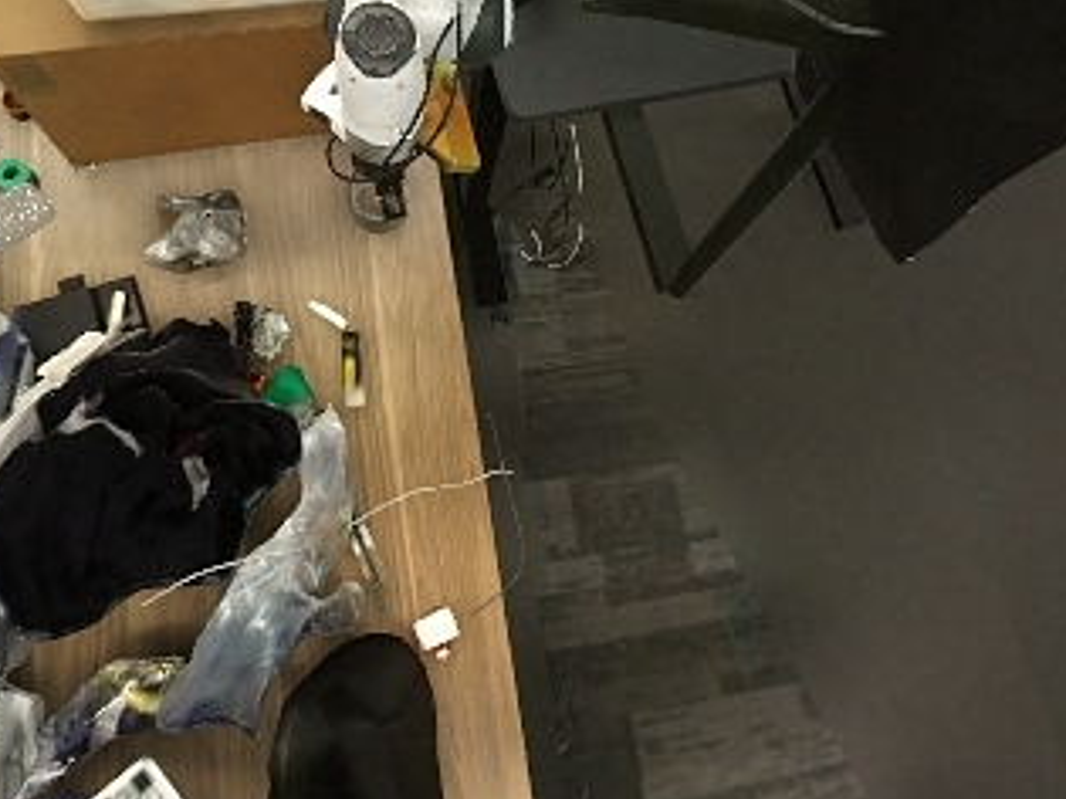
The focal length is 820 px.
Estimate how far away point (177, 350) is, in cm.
101.4
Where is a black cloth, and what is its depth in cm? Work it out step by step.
Location: (147, 516)
Edge pixels: (35, 413), (236, 571)
Size in the image = sqrt((236 - 35)^2 + (571 - 413)^2) = 256 px
Actual size ≈ 29.5 cm
Distance from the camera = focal length * actual size / size in the image = 820 * 29.5 / 256 = 94.5 cm
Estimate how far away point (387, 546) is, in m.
1.066
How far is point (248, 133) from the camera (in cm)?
117.3
